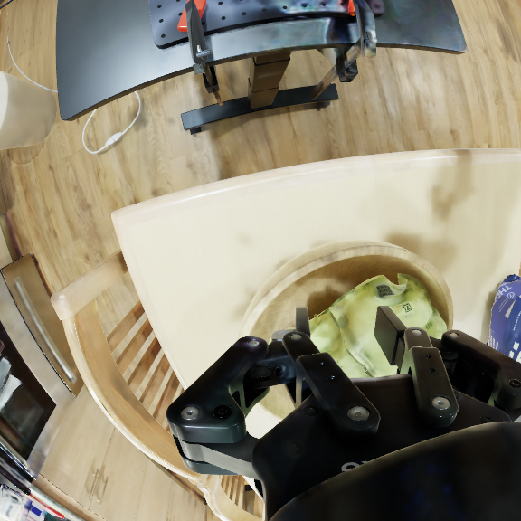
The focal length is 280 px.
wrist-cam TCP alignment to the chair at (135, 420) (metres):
left by 0.293, down by 0.262
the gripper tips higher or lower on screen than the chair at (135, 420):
higher
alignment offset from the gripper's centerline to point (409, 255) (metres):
right by 0.088, up by 0.020
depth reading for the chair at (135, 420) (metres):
0.349
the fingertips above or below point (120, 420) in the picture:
above
